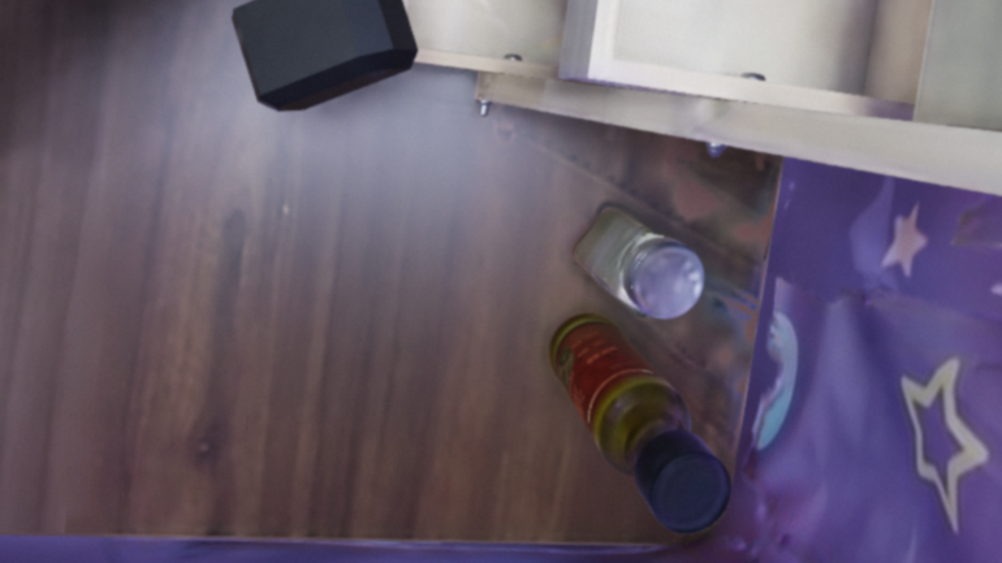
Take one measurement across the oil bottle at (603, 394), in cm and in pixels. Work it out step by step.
True size ≈ 4.3 cm
Opposite edges: (580, 414), (646, 360)
Apparent size = √((646 − 580)² + (414 − 360)²) = 85 px
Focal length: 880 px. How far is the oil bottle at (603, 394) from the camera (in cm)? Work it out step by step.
Depth = focal length × true size ÷ apparent size = 880 × 4.3 ÷ 85 = 44.5 cm
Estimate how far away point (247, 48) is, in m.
0.322
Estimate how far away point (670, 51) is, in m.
0.335
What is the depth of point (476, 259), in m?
0.517
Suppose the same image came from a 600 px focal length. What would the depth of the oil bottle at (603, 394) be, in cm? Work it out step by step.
Depth = focal length × true size ÷ apparent size = 600 × 4.3 ÷ 85 = 30.4 cm
